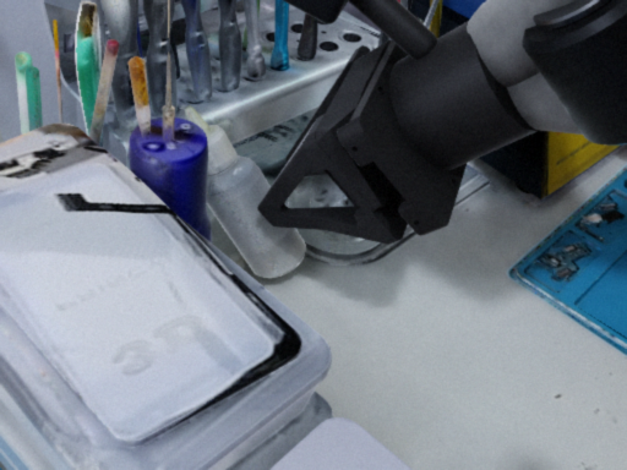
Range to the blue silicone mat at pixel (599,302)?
~0.482m
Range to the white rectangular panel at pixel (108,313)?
~0.291m
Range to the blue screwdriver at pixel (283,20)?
~0.455m
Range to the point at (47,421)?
~0.258m
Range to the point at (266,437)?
~0.301m
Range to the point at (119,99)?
~0.402m
